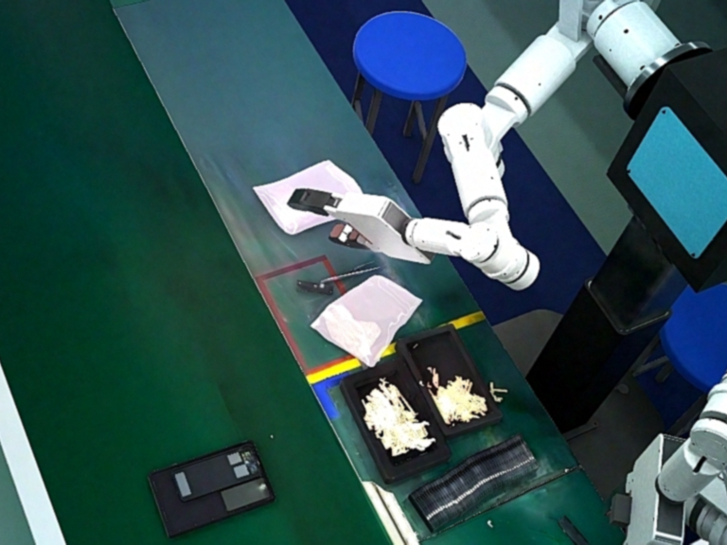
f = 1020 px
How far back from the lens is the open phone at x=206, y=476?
The camera is separated from the open phone at x=206, y=476 by 1.76 metres.
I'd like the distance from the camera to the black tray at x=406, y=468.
Measured from the camera, the black tray at x=406, y=468 is 1.81 metres away.
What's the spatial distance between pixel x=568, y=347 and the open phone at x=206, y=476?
Taking depth into account, pixel x=568, y=347 and the open phone at x=206, y=476 are 0.87 metres apart.
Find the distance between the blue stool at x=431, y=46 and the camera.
The range from the camera to the blue stool at x=431, y=46 is 2.87 metres.
